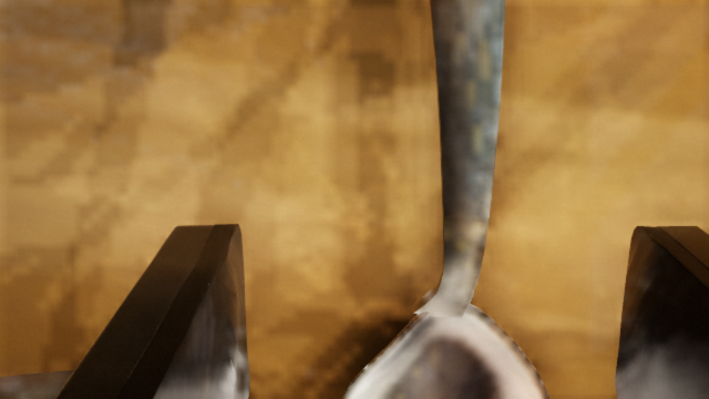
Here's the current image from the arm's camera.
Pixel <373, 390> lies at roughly 12.6 centimeters from the camera.
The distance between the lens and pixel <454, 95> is 8.6 centimeters.
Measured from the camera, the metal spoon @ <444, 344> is 12.3 centimeters away.
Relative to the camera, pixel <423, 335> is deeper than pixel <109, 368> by 7.1 centimeters.
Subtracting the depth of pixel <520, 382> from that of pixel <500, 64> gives -3.8 centimeters.
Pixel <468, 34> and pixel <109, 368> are 5.4 centimeters apart.
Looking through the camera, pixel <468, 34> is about 8.3 centimeters away.
